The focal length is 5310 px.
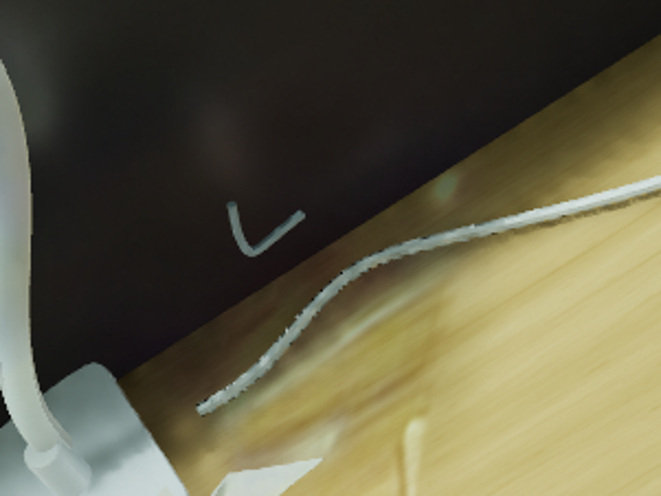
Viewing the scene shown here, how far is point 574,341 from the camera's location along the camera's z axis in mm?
1727

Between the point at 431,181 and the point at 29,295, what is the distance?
0.142 m

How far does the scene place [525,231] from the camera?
176.2 centimetres

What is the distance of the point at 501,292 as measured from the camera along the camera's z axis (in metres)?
1.753

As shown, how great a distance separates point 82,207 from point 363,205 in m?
0.101

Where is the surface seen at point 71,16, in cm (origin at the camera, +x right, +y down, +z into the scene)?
(-8.3, -7.4, 169.1)

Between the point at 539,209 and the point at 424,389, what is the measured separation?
0.071 meters

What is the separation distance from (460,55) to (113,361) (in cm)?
16.3

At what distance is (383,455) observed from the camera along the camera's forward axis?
1740mm

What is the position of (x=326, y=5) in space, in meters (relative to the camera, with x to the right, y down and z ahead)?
(-0.001, -0.079, 1.722)

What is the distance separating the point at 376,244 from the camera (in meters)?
1.791

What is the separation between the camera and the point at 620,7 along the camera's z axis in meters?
1.763

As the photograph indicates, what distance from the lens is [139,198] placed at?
1.756 m

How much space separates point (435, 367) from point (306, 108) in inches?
3.76

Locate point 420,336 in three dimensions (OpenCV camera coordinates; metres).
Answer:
(0.030, 0.029, 1.760)

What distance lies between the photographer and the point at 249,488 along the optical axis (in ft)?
5.776

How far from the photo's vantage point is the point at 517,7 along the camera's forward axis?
68.84 inches
